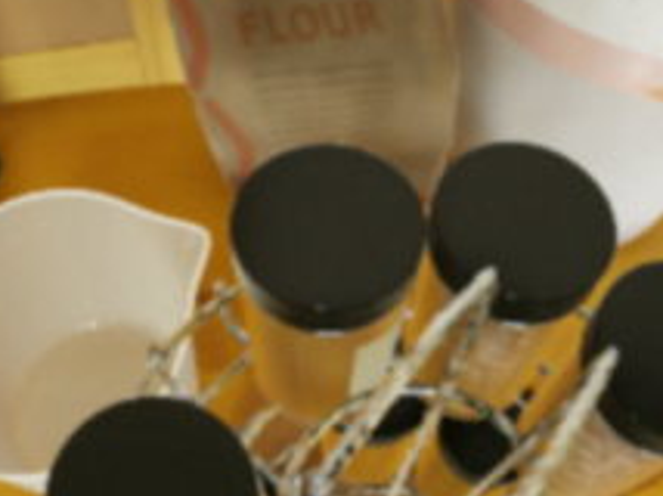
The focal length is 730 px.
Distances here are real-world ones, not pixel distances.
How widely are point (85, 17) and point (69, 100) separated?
0.236ft

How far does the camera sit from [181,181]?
1.509 feet

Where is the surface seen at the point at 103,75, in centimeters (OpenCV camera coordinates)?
(-15.7, -12.4, 48.9)

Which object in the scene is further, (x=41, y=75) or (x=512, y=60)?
(x=41, y=75)

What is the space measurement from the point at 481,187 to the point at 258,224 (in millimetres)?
52

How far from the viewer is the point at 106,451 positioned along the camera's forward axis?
13.6cm

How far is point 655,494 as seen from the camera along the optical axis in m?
0.36

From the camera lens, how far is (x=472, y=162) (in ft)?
0.56

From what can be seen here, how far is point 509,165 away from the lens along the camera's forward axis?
0.17m

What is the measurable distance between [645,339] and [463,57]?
25.3 centimetres

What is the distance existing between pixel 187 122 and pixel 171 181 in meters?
0.05

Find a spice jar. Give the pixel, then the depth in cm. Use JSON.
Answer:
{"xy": [314, 373], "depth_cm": 18.4}

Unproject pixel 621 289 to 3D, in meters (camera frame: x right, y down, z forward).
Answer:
(0.064, 0.008, 0.154)

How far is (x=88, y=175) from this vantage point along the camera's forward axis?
0.46 m

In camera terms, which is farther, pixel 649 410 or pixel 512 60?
pixel 512 60

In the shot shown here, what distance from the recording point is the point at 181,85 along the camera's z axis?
1.652ft

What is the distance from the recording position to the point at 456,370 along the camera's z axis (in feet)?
0.58
